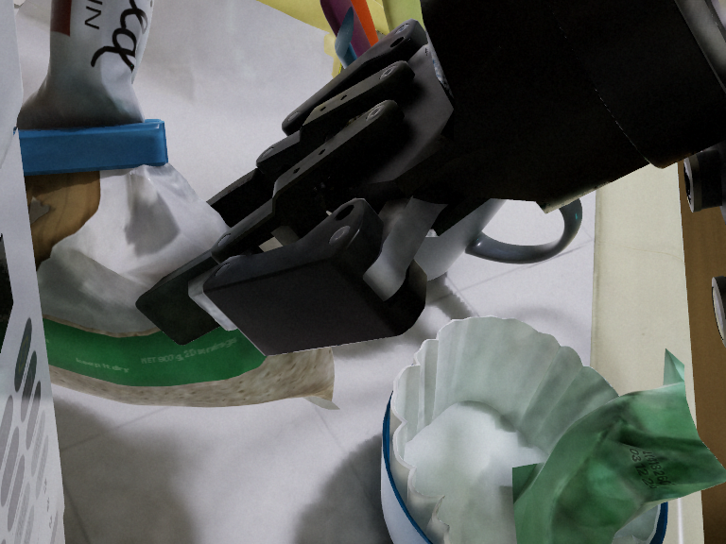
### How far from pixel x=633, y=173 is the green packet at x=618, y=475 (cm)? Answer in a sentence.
The green packet at x=618, y=475 and pixel x=633, y=173 are 30.1 centimetres apart.

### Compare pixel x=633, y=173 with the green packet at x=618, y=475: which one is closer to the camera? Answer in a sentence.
For pixel x=633, y=173 versus the green packet at x=618, y=475, closer to the camera is the green packet at x=618, y=475.

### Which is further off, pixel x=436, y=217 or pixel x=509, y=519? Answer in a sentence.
Of pixel x=436, y=217 and pixel x=509, y=519, the camera is farther from pixel x=509, y=519.

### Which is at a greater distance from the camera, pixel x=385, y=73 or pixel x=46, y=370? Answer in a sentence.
Of pixel x=385, y=73 and pixel x=46, y=370, the one farther from the camera is pixel x=385, y=73.

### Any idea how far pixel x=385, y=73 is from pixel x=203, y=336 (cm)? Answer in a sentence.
Measured point to point, pixel x=385, y=73 and pixel x=203, y=336 are 10.4 centimetres apart.

